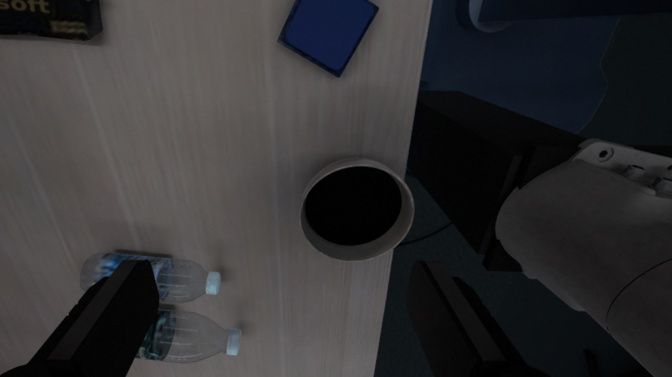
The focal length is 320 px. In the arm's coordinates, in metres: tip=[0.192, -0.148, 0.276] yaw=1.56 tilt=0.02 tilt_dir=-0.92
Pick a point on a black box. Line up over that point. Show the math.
Black box: pixel (6, 9)
Going straight down, the gripper lands at: (293, 110)
Offset right in the picture ≈ -0.248 m
Offset up in the picture ≈ 0.090 m
Picture right, in the arm's axes = (cos(yaw), sin(yaw)) = (cos(1.56), sin(1.56)) = (0.011, 1.000)
Picture up, in the arm's axes = (-sin(yaw), cos(yaw)) = (-1.000, 0.011)
Move = offset right × picture right + offset up × picture up = -0.248 × (0.011, 1.000) + 0.090 × (-1.000, 0.011) = (-0.093, -0.247) m
New position = tip + move = (0.192, -0.148) + (-0.093, -0.247) = (0.099, -0.395) m
Distance to move = √((-0.093)² + (-0.247)²) = 0.264 m
Already lined up (within 0.02 m)? 0.264 ≥ 0.02, so no
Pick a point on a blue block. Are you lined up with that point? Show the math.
Blue block: pixel (321, 27)
Going straight down, the gripper lands at: (293, 110)
Offset right in the picture ≈ 0.023 m
Offset up in the picture ≈ 0.076 m
Picture right, in the arm's axes = (cos(yaw), sin(yaw)) = (cos(1.56), sin(1.56)) = (0.011, 1.000)
Picture up, in the arm's axes = (-sin(yaw), cos(yaw)) = (-1.000, 0.011)
Move = offset right × picture right + offset up × picture up = 0.023 × (0.011, 1.000) + 0.076 × (-1.000, 0.011) = (-0.076, 0.024) m
New position = tip + move = (0.192, -0.148) + (-0.076, 0.024) = (0.116, -0.124) m
Distance to move = √((-0.076)² + 0.024²) = 0.080 m
Lined up (within 0.02 m)? 0.080 ≥ 0.02, so no
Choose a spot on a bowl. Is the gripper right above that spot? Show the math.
Bowl: pixel (343, 224)
Going straight down, the gripper lands at: (293, 110)
Offset right in the picture ≈ 0.057 m
Offset up in the picture ≈ -0.118 m
Picture right, in the arm's axes = (cos(yaw), sin(yaw)) = (cos(1.56), sin(1.56)) = (0.011, 1.000)
Picture up, in the arm's axes = (-sin(yaw), cos(yaw)) = (-1.000, 0.011)
Move = offset right × picture right + offset up × picture up = 0.057 × (0.011, 1.000) + (-0.118) × (-1.000, 0.011) = (0.119, 0.056) m
New position = tip + move = (0.192, -0.148) + (0.119, 0.056) = (0.311, -0.092) m
Distance to move = √(0.119² + 0.056²) = 0.132 m
Lined up (within 0.02 m)? 0.132 ≥ 0.02, so no
